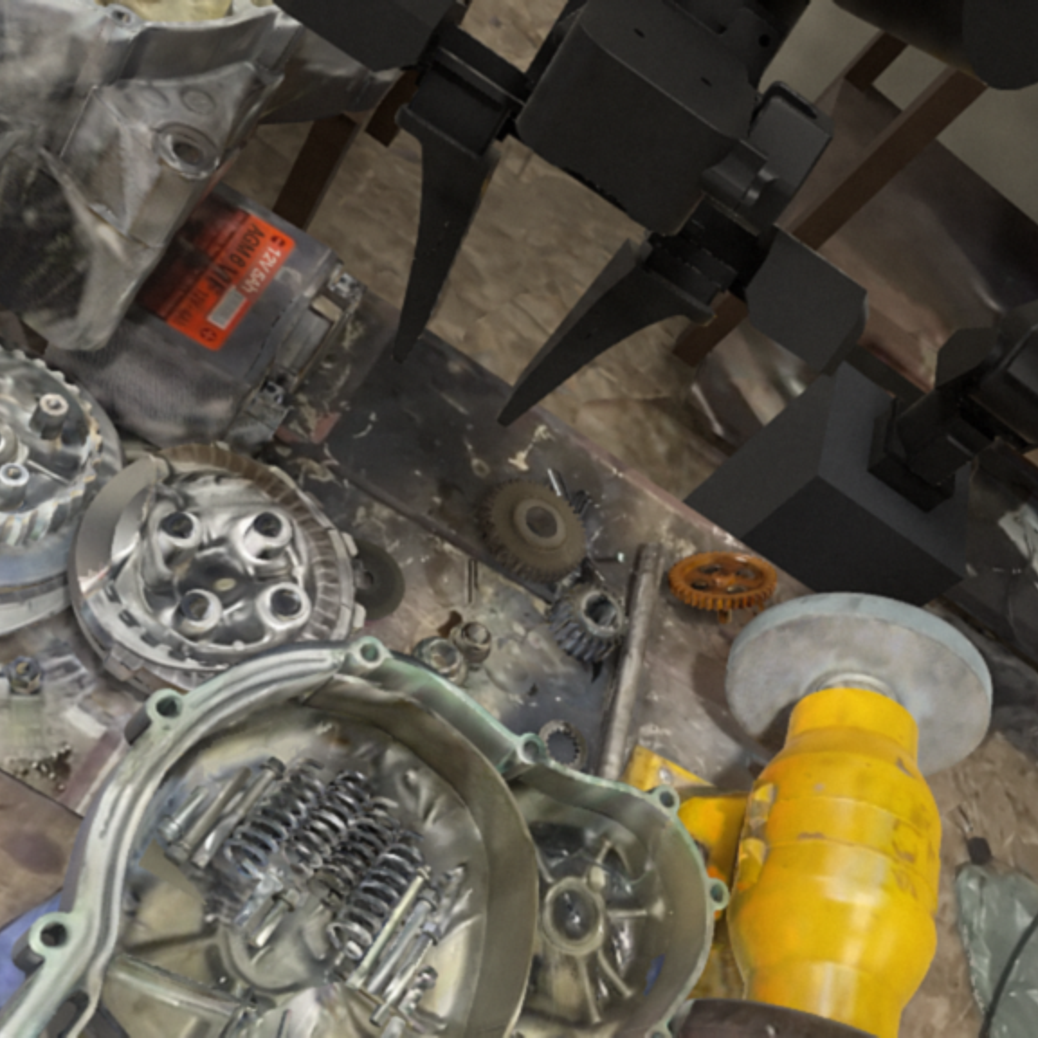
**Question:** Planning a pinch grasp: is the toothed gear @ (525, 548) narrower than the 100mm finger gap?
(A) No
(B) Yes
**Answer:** B

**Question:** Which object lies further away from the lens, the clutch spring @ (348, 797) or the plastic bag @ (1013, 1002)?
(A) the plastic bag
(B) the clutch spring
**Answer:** A

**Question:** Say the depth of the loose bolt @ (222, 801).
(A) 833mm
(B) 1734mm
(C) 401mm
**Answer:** C

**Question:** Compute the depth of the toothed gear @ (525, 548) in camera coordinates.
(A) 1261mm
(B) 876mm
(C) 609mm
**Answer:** C

